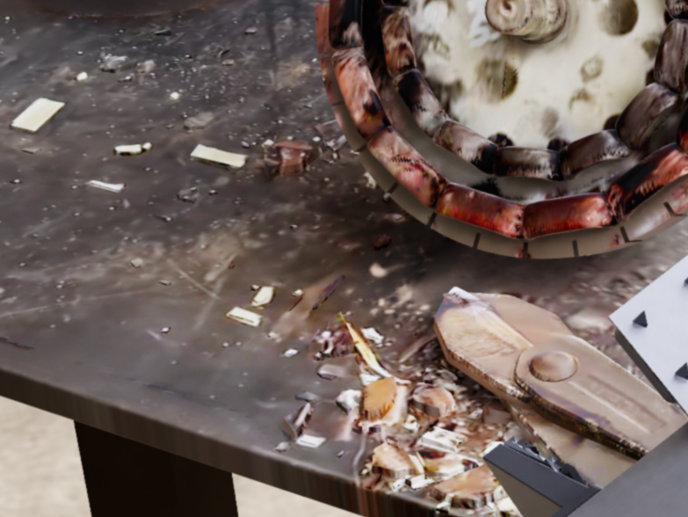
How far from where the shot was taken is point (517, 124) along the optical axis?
1018 millimetres

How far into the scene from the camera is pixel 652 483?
29.92 inches

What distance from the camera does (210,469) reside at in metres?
1.219

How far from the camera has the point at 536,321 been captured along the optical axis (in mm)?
1001

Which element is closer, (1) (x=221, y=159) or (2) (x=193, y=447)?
(2) (x=193, y=447)

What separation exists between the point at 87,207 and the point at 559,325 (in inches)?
7.23

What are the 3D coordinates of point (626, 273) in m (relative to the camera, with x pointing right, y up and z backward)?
(0.090, -0.005, -1.029)

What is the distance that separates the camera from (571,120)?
3.315 ft

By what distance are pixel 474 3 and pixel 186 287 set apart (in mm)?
131

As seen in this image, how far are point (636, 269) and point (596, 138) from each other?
0.053 metres

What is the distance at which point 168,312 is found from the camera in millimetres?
1037

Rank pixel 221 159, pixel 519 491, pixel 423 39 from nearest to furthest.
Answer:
pixel 519 491
pixel 423 39
pixel 221 159

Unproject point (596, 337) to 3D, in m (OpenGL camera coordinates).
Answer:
(0.078, -0.024, -1.003)

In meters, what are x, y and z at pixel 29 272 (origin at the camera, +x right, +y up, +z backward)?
(-0.104, -0.004, -1.063)

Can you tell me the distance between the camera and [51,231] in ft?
3.548

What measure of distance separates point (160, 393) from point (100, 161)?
138mm

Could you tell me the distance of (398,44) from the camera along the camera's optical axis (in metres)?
1.025

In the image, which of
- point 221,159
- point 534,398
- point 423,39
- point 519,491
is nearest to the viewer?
point 519,491

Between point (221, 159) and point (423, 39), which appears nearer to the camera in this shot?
point (423, 39)

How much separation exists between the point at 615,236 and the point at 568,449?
8.8 centimetres

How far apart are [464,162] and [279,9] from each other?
182 millimetres

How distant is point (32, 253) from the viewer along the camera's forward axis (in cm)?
107.2

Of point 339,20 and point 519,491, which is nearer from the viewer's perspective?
point 519,491
